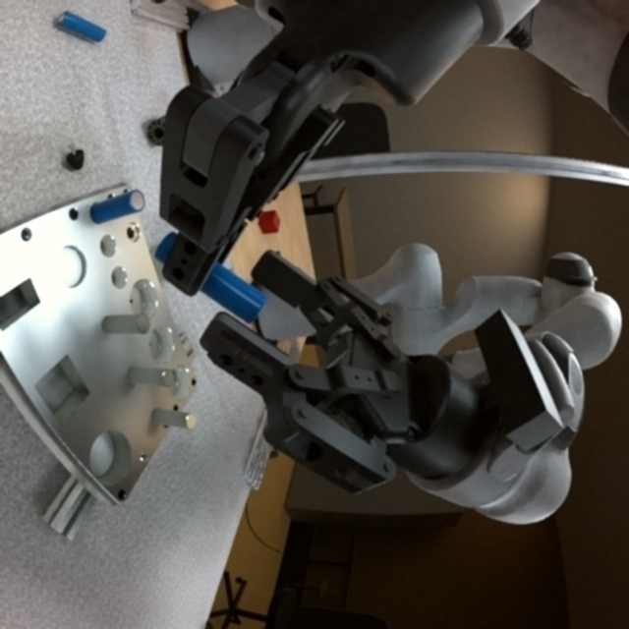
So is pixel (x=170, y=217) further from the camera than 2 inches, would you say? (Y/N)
Y.
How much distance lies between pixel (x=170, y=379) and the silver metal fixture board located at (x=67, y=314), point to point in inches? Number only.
4.0
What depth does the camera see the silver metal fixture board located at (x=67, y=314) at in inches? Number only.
7.4
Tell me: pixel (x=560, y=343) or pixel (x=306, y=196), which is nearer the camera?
pixel (x=560, y=343)
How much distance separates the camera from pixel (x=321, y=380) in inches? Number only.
5.7
